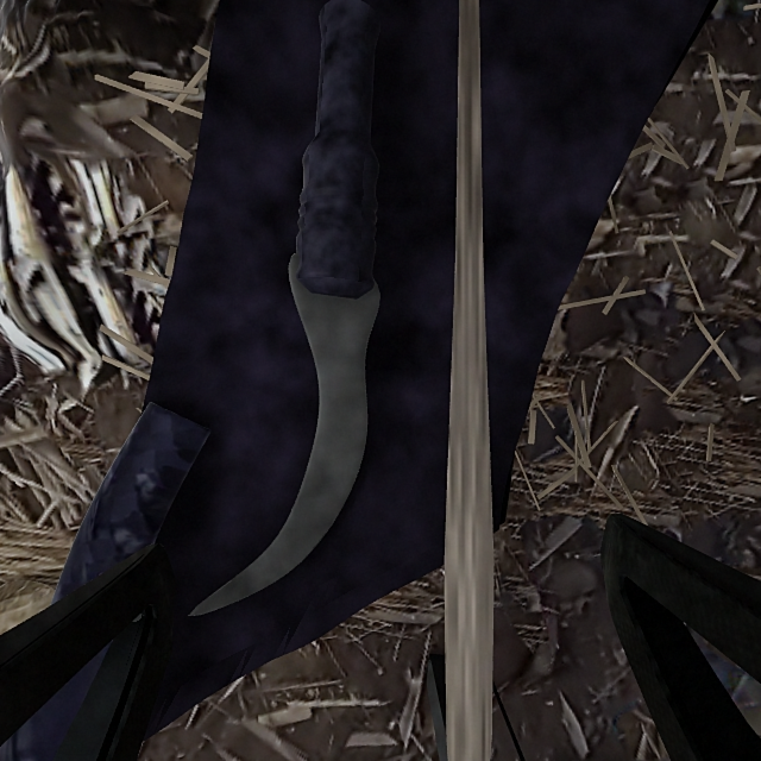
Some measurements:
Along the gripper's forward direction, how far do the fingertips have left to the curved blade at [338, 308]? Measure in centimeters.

About 13.8 centimeters

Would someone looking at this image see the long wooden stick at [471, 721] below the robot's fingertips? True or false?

True

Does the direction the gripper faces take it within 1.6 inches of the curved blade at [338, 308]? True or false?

True

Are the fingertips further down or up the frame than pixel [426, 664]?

Up

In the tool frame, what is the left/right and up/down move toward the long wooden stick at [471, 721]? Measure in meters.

0.042 meters right; 0.146 meters down

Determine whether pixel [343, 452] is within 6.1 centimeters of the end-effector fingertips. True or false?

False

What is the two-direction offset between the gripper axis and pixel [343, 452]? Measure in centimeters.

1.7 centimeters left; 4.7 centimeters down

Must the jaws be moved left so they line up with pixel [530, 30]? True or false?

False

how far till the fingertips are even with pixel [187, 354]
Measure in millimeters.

About 146 millimeters

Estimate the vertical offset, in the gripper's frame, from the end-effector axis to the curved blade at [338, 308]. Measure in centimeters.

2.1 centimeters up

